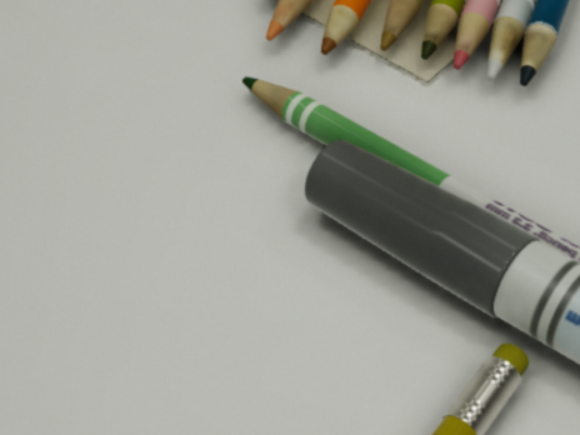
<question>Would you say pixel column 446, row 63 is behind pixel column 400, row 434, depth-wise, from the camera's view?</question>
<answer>Yes.</answer>
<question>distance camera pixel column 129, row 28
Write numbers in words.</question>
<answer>Three hundred seven millimetres.</answer>
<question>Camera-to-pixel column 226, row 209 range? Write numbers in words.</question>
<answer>Two hundred sixty-eight millimetres.</answer>
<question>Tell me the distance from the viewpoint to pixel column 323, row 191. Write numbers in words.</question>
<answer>Two hundred fifty-two millimetres.</answer>
